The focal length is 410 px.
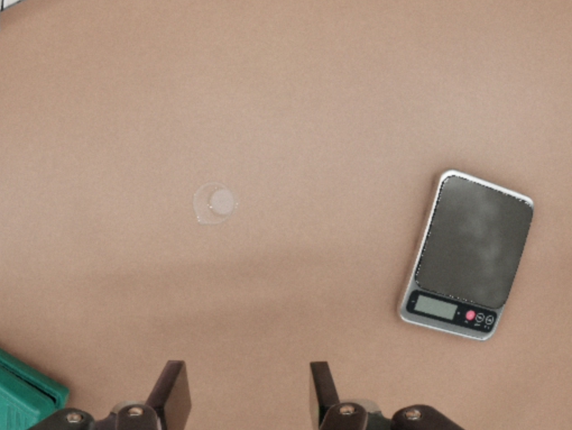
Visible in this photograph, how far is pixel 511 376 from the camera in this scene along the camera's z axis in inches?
20.49

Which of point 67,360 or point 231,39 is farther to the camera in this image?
point 67,360

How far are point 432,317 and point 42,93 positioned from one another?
633 millimetres

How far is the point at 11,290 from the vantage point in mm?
546

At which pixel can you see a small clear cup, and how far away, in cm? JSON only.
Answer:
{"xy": [206, 210], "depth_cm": 50.7}

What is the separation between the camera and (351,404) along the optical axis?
4.38 inches

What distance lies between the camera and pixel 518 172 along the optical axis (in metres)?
0.505

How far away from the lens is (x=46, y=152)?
1.740ft

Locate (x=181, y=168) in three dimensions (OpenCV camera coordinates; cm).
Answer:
(-13.5, -6.0, 52.3)

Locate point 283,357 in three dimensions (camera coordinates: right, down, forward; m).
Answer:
(-0.002, 0.190, 0.532)

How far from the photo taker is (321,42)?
50.7 cm

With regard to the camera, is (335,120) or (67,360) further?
(67,360)

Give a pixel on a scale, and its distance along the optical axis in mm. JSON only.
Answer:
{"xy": [448, 276], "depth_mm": 491}

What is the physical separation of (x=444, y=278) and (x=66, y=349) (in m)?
0.550

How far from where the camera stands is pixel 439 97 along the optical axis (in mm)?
504

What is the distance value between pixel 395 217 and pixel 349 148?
0.104 m

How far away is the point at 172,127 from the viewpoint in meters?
0.521

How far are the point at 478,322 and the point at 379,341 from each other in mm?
136
